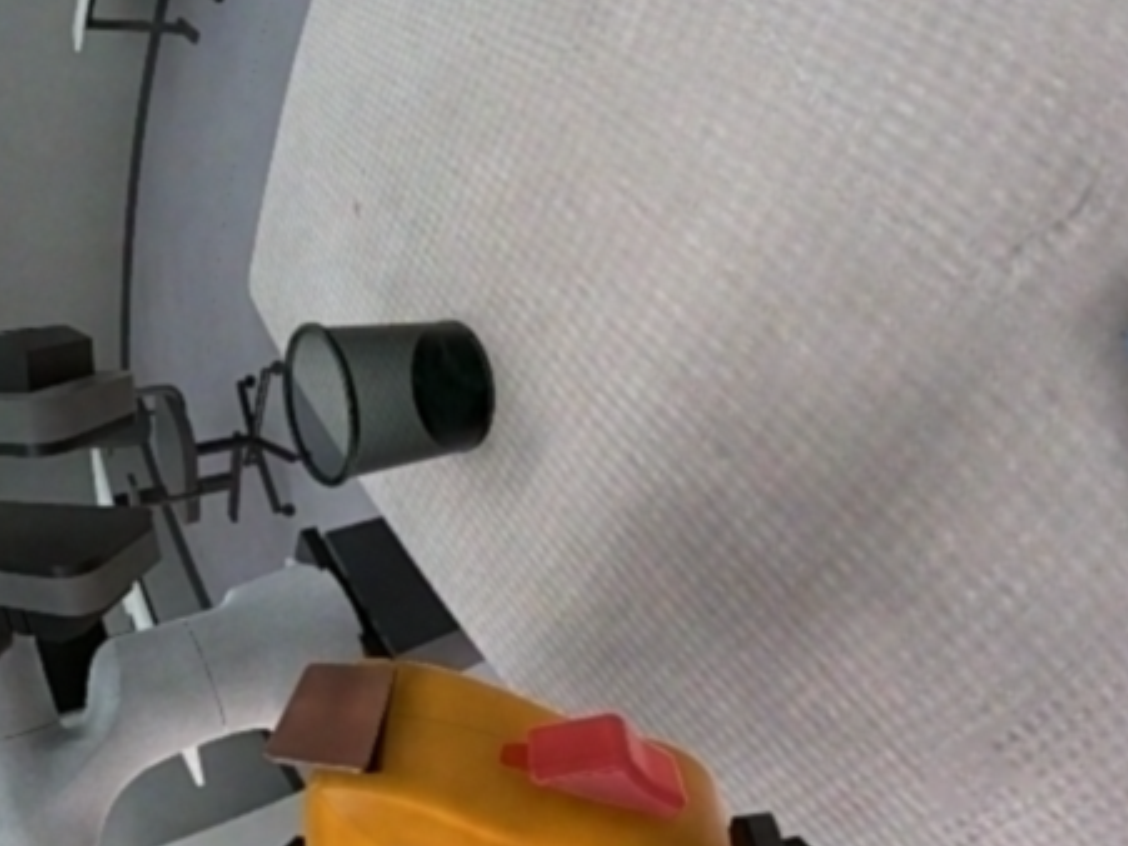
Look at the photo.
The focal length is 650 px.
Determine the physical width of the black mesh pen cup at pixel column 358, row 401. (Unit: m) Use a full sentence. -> For the black mesh pen cup at pixel column 358, row 401, the width is 0.077 meters.
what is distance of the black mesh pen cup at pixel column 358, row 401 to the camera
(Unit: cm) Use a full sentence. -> From the viewpoint of this photo, the black mesh pen cup at pixel column 358, row 401 is 30.4 centimeters away.
